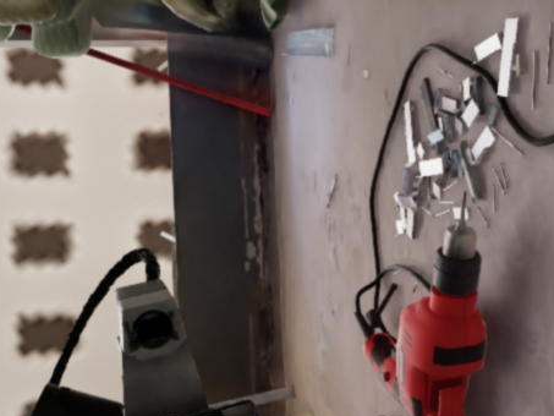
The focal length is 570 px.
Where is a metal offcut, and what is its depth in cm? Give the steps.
Location: (510, 47)
Edges: (503, 96), (512, 18)
Span in pixels = sqrt((512 - 503)**2 + (96 - 18)**2) = 79 px
Actual span ~ 6.3 cm
Depth = focal length * actual span / span in pixels = 570 * 6.3 / 79 = 45.5 cm
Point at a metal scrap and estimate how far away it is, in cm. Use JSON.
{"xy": [426, 98], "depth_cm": 64.4}
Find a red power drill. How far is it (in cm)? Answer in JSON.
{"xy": [448, 360], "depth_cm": 52.1}
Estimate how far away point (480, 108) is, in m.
0.53
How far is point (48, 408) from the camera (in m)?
0.38
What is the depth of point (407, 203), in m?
0.69
